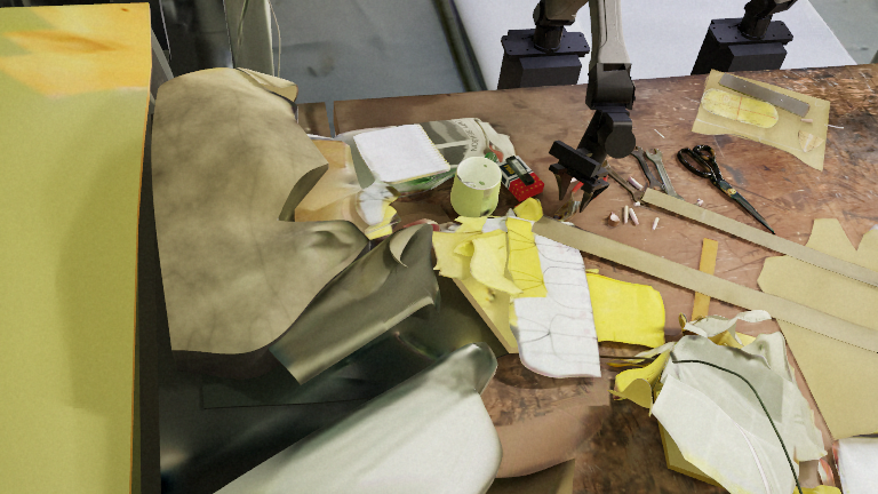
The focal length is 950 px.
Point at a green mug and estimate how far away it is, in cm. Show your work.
Pixel: (483, 167)
Endpoints: (471, 217), (480, 156)
Apparent size = √((480 − 471)² + (217 − 156)²) = 62 px
Actual size ≈ 11.8 cm
Distance from the camera = focal length × actual size ÷ apparent size = 950 × 11.8 ÷ 62 = 180.8 cm
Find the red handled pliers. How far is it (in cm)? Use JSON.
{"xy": [563, 216], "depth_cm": 184.3}
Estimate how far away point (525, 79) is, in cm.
214.9
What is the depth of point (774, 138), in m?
2.051
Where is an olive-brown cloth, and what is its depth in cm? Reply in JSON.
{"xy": [376, 292], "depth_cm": 161.5}
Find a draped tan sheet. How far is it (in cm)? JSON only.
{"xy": [216, 158], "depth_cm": 171.1}
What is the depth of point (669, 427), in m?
1.415
